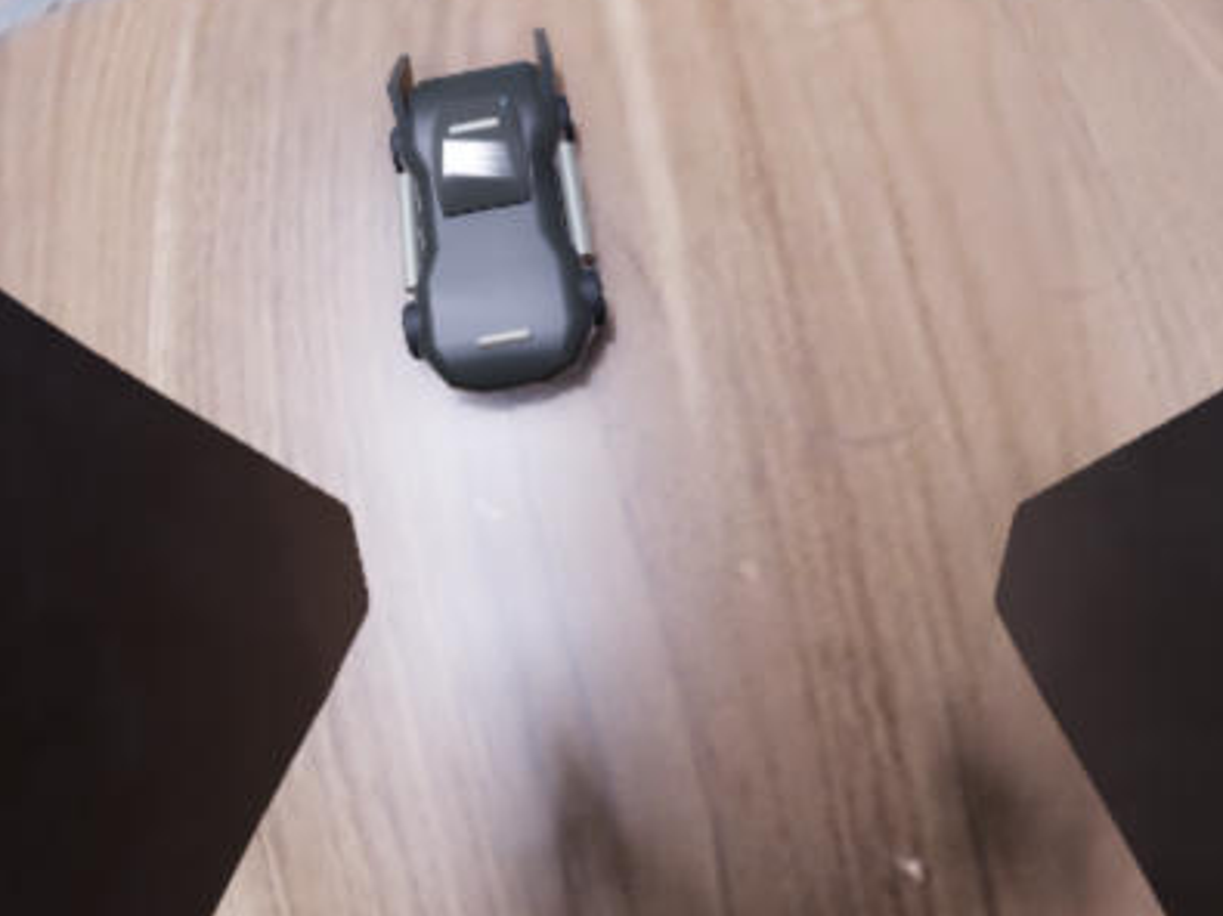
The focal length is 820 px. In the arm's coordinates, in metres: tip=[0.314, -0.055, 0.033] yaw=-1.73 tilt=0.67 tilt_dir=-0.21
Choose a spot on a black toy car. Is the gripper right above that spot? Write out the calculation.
Black toy car: pixel (500, 122)
Spot straight below the gripper: (661, 587)
Error right in the picture ≈ -0.029 m
Error up in the picture ≈ 0.080 m
Picture right, in the arm's axes = (cos(yaw), sin(yaw)) = (cos(-1.73), sin(-1.73)) = (-0.159, -0.987)
Picture up, in the arm's axes = (-sin(yaw), cos(yaw)) = (0.987, -0.159)
Move = error right × picture right + error up × picture up = -0.029 × (-0.159, -0.987) + 0.080 × (0.987, -0.159) = (0.084, 0.016) m
Target = tip + move = (0.314, -0.055) + (0.084, 0.016) = (0.398, -0.039) m
Distance to move = √(0.084² + 0.016²) = 0.086 m
Lined up (within 0.02 m)? 0.086 ≥ 0.02, so no
